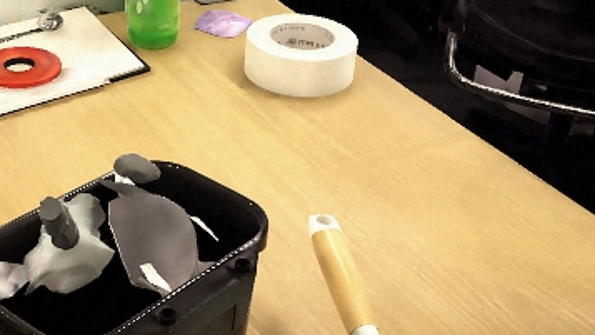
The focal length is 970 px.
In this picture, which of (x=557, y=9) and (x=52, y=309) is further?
(x=557, y=9)

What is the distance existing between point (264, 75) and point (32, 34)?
312 mm

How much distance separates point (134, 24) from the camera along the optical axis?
3.971 ft

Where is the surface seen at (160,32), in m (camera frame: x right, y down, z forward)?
(-0.171, -0.169, 1.210)

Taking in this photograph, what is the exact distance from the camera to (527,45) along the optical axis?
2.033 meters

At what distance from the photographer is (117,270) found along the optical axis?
708 millimetres

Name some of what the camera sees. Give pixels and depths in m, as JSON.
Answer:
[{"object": "white pot", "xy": [339, 270], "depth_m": 0.730}, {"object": "red ring", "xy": [32, 77], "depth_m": 1.102}, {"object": "grey waste", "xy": [137, 220], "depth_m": 0.616}, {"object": "white tape roll", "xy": [289, 50], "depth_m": 1.142}]

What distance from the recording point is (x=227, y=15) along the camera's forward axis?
4.365 ft

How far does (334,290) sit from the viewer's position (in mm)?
721

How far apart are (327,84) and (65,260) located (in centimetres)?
60.6

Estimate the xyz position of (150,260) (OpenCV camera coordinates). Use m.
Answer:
(-0.094, 0.060, 0.615)

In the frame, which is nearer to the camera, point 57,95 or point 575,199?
point 57,95

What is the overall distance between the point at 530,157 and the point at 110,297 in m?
1.777

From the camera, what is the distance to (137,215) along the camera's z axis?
61.6cm

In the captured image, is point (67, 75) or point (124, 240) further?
point (67, 75)

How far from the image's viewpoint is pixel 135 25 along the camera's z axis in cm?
120.9

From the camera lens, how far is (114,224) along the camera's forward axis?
60.8 cm
